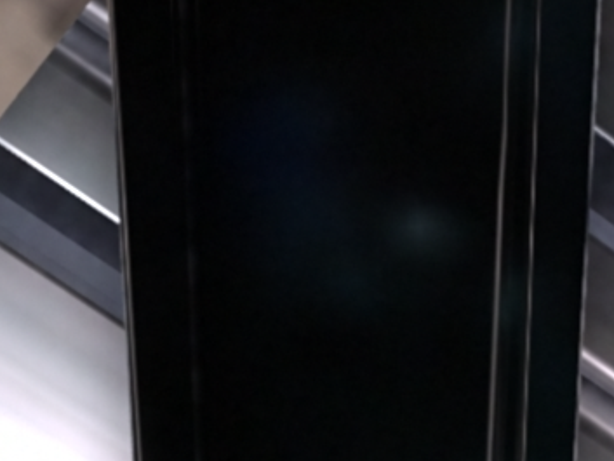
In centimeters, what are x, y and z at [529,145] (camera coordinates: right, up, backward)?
(2.2, 0.8, -13.1)

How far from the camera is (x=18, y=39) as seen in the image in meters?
0.133

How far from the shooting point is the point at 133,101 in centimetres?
12.2

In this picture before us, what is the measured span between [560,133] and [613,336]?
3.3cm

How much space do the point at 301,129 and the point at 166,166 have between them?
0.051 ft

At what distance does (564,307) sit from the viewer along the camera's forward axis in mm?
137

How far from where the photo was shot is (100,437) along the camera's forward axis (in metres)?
0.160

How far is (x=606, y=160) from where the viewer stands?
155 millimetres

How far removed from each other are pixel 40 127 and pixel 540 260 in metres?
0.055

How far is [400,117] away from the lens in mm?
132

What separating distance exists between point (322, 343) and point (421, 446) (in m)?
0.016

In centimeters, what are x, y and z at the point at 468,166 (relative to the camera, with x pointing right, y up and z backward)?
(1.6, 0.6, -13.4)

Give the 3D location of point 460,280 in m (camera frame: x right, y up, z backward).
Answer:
(0.016, -0.005, -0.139)

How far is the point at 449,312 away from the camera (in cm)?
14.0

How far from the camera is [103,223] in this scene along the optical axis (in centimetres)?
16.1

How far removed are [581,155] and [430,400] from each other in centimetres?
3.2

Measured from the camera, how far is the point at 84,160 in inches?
5.81
